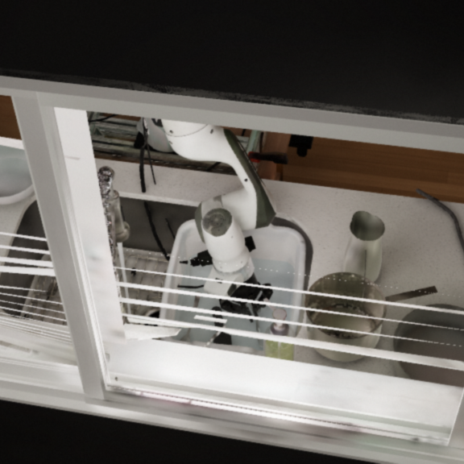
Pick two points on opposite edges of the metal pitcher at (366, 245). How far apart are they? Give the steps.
Actual size ≈ 7.3 cm
Edges: (348, 242), (381, 248)
Size in the image = √((381 − 348)² + (248 − 242)²) = 34 px
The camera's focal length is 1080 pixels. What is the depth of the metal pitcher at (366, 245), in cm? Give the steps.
Distance = focal length × actual size / size in the image = 1080 × 7.3 / 34 = 231.9 cm
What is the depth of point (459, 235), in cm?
248.4
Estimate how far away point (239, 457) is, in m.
2.085
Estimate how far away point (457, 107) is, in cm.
125.4
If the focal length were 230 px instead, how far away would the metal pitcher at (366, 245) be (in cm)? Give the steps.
Distance = focal length × actual size / size in the image = 230 × 7.3 / 34 = 49.4 cm
